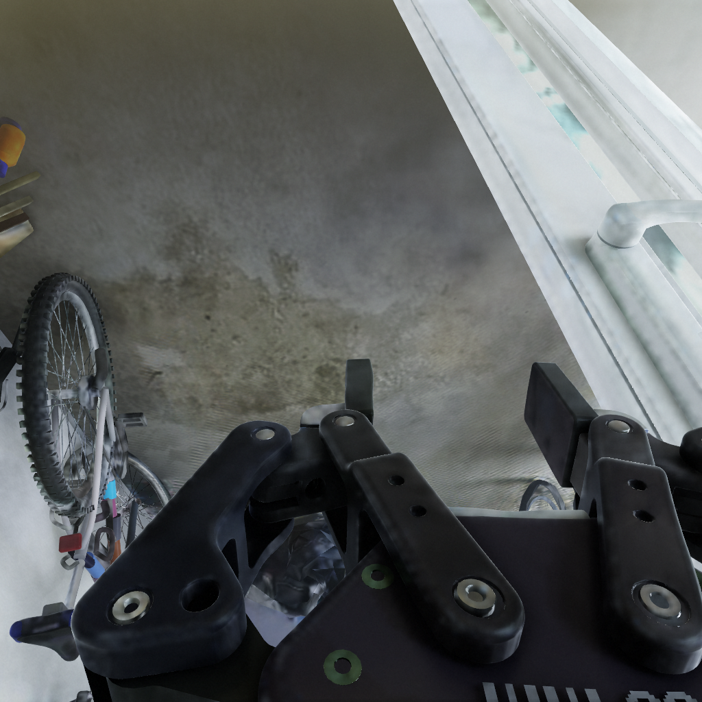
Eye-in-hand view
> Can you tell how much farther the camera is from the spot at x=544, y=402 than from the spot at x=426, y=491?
60 millimeters
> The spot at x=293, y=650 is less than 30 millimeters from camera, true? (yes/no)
no
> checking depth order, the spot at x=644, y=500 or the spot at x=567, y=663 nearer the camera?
the spot at x=567, y=663
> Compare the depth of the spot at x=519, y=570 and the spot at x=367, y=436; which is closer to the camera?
the spot at x=519, y=570
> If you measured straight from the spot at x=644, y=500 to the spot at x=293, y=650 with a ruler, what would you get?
65 millimeters
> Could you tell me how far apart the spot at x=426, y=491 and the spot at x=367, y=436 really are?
26 millimeters
